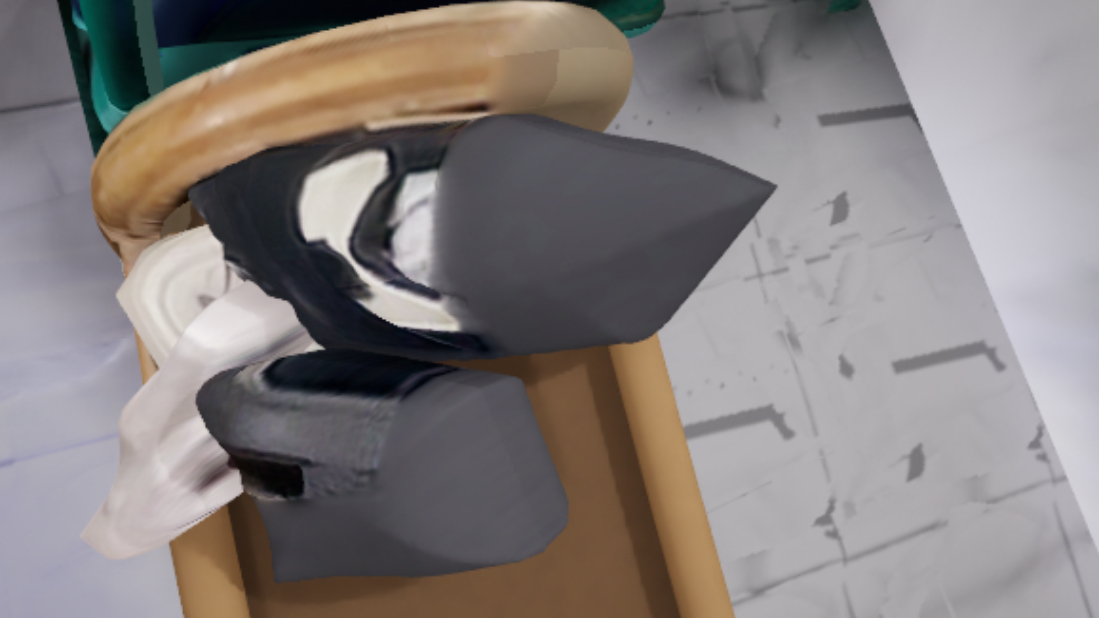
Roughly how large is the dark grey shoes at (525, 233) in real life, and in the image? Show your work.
Actual span ≈ 18.5 cm
Edges: (228, 265), (760, 208)
Span in pixels = √((760 − 228)² + (265 − 208)²) = 535 px
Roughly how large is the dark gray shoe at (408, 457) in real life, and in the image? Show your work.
Actual span ≈ 9.9 cm
Edges: (241, 485), (543, 435)
Span in pixels = √((543 − 241)² + (485 − 435)²) = 306 px
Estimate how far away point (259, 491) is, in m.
0.26
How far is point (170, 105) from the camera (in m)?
0.25
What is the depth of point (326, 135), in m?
0.23
